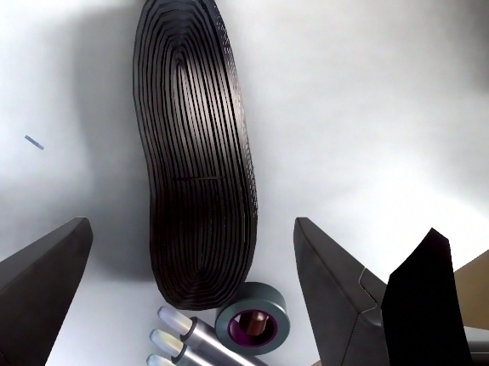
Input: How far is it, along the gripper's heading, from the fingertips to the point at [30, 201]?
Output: Approximately 5.1 cm.
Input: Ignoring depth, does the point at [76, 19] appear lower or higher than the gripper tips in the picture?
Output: In the picture, the point at [76, 19] appears higher than the gripper tips.
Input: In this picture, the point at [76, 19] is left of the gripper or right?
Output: That's left.
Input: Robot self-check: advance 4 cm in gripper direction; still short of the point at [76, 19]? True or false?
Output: True.
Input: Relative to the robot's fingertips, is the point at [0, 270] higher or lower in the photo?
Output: In the photo, the point at [0, 270] appears lower than the robot's fingertips.
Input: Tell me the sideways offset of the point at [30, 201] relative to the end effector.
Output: Around 9.4 cm left.
